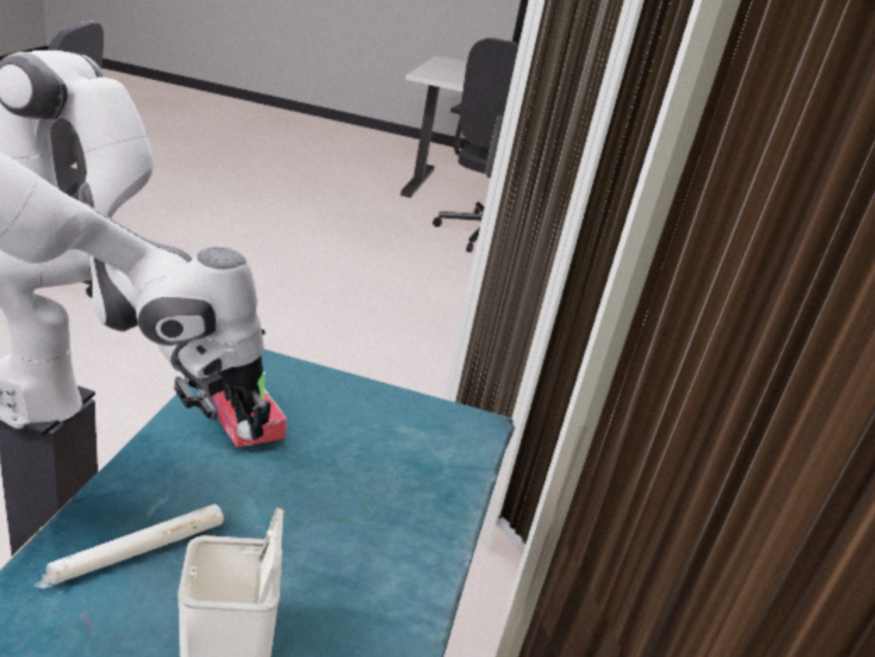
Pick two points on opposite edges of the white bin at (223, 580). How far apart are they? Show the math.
Real size ≈ 14.1 cm
Edge pixels: (178, 592), (279, 596)
Apparent size = √((279 − 178)² + (596 − 592)²) = 101 px
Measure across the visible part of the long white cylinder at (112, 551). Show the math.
Real size ≈ 31.2 cm
Edge pixels: (42, 577), (222, 512)
Apparent size = √((222 − 42)² + (577 − 512)²) = 191 px
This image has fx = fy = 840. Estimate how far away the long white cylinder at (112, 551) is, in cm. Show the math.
Depth = focal length × real size ÷ apparent size = 840 × 31.2 ÷ 191 = 137.2 cm
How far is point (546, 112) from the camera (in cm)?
226.7
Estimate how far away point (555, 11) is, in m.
2.222
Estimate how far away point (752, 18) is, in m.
0.978
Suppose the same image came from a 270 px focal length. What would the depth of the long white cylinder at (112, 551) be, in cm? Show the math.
Depth = focal length × real size ÷ apparent size = 270 × 31.2 ÷ 191 = 44.1 cm
